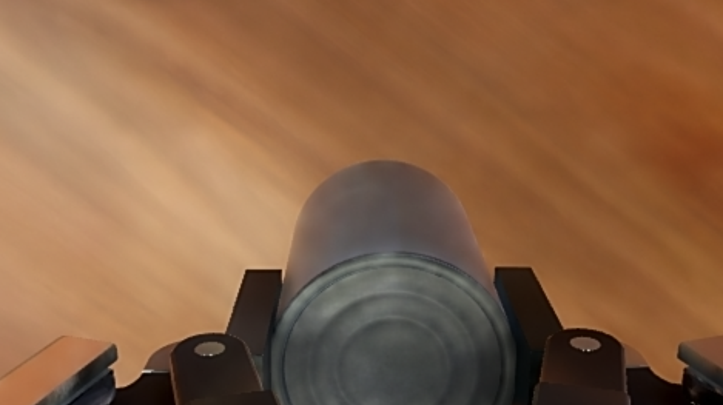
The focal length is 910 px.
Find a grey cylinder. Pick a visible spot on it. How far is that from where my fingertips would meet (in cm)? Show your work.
Where the fingertips would meet: at (386, 312), depth: about 18.3 cm
Grey cylinder: at (370, 350), depth: about 15.6 cm
Forward = object depth - fingertip depth = 15.6 - 18.3 = -2.7 cm
Right of the fingertips: about -0.4 cm
Down from the fingertips: about 0.2 cm
Straight-line distance = sqrt(forward^2 + right^2 + down^2) = sqrt((-2.7)^2 + (-0.4)^2 + 0.2^2) = 2.7 cm
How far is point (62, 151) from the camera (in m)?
0.279
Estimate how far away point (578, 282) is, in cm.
29.3
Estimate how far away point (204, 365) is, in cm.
12.9
